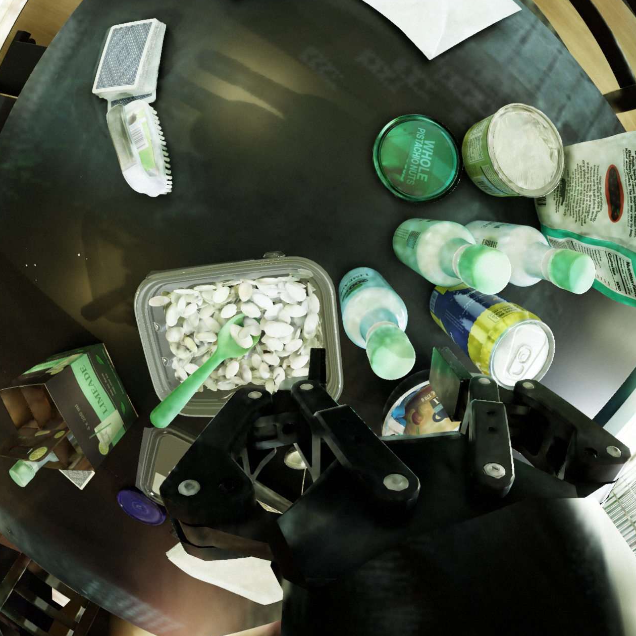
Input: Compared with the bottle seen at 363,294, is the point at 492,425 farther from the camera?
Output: Nope.
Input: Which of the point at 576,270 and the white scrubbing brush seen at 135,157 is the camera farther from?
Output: The white scrubbing brush seen at 135,157.
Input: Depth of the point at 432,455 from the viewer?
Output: 8.6 centimetres.
